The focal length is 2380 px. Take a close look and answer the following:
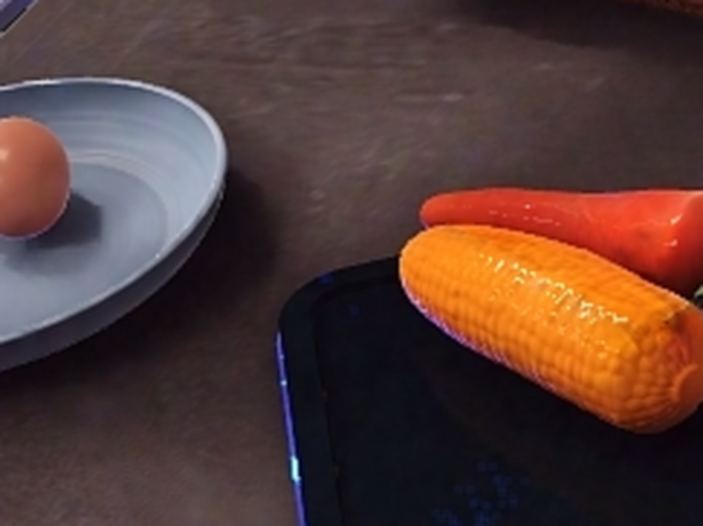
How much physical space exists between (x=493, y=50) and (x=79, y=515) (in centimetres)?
30.9

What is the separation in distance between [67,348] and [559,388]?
0.21 metres

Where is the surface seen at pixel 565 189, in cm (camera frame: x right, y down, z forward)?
(8.1, -2.8, 89.8)

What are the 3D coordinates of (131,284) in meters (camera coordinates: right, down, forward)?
(-0.079, 0.008, 0.853)

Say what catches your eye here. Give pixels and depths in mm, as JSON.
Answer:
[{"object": "yellow-orange vegetable", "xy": [519, 325], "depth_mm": 764}, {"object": "egg", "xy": [36, 183], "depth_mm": 915}]

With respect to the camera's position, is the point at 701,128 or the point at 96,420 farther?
the point at 701,128

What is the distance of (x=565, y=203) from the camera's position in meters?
0.82

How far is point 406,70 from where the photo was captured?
1.00m

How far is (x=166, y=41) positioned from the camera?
1.07m

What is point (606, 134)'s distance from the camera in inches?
36.43

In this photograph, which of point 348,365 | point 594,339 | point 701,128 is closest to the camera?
point 594,339

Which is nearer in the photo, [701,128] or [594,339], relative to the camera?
[594,339]

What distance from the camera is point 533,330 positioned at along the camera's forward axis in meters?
0.76

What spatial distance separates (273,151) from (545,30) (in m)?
0.13

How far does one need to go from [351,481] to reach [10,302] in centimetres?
19.5

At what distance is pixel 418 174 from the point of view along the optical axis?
3.048ft

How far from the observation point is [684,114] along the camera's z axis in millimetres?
926

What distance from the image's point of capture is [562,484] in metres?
0.75
